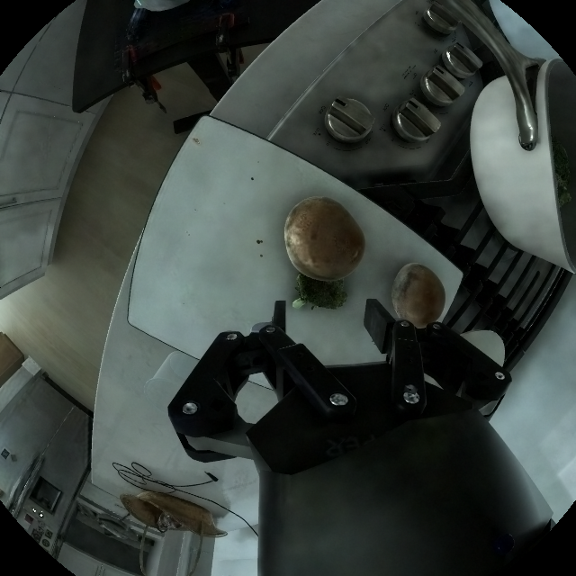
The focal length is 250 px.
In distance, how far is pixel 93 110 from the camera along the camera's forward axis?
0.715 meters

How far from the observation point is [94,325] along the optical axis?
1345mm

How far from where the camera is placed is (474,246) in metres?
0.274

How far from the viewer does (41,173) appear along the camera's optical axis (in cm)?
65.6

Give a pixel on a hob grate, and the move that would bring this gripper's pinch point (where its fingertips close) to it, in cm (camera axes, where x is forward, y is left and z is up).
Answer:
(416,188), offset (1.8, -8.9, 10.5)

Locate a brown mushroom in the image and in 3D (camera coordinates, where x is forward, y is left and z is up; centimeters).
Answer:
(320, 232), at (14.8, -2.0, 3.4)

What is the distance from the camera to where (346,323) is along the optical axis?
0.227 meters

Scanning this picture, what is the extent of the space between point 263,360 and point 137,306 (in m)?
0.169

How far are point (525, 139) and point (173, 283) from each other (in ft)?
1.000

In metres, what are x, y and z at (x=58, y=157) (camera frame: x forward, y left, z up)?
(0.707, 1.129, 0.639)

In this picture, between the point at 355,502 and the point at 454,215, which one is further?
the point at 454,215

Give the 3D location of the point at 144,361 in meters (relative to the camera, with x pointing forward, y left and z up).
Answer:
(0.307, 0.209, -0.107)

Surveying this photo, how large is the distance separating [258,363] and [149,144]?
1342mm

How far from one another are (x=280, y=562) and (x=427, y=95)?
321mm

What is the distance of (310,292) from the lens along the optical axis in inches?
7.62

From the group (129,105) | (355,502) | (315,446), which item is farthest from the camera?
(129,105)

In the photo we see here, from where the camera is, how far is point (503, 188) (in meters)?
0.135

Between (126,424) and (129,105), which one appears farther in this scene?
(129,105)

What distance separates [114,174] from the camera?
101.0cm
